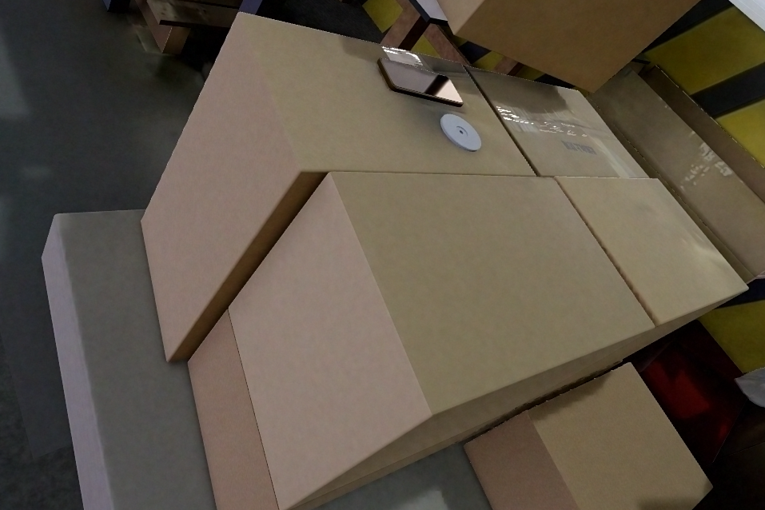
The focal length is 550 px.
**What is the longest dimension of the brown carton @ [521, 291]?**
Roughly 22 inches

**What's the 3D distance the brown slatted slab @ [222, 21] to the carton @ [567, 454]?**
Roughly 59 inches

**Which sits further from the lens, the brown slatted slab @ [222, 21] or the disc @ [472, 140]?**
The brown slatted slab

